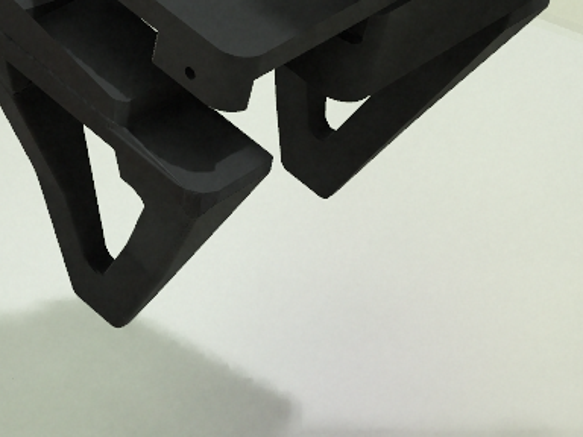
The spot at (298, 138) appears at a camera distance of 19.4 in.
The camera's distance to the spot at (72, 263) is greater than its distance to the spot at (107, 100) by 2.5 in.
The spot at (126, 85) and the spot at (298, 138) sit about 4.2 in from each other.
The distance from the spot at (107, 100) to the spot at (178, 179) is 0.8 in.
The distance from the camera to the spot at (105, 50) is 15.6 in.
Along the camera's viewing axis, the spot at (163, 73) is 15.5 in out.
The distance separating the spot at (163, 73) and the spot at (72, 263) is roughly 2.8 in.
